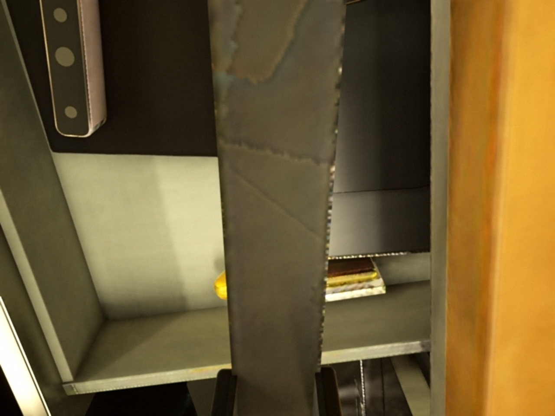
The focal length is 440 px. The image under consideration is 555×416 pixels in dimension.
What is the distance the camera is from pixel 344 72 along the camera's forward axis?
0.777 ft

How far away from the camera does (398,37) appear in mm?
231

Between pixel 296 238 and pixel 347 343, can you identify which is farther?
pixel 347 343

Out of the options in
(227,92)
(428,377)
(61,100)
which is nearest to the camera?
(227,92)

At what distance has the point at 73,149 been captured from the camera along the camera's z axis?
0.24m

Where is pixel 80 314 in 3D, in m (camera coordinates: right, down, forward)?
(-0.127, 0.069, 0.284)

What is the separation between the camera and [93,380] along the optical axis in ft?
0.86

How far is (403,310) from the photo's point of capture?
288mm

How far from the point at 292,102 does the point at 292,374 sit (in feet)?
0.27

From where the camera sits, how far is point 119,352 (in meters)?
0.28

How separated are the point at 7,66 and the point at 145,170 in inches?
3.61

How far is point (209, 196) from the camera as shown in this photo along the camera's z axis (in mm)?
287

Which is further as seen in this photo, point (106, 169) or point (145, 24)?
point (106, 169)

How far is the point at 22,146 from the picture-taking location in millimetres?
244

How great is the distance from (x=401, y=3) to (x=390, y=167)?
0.09 meters

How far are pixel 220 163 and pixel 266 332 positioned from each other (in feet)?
0.17

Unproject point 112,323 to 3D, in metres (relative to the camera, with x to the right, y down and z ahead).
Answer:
(-0.118, 0.082, 0.316)
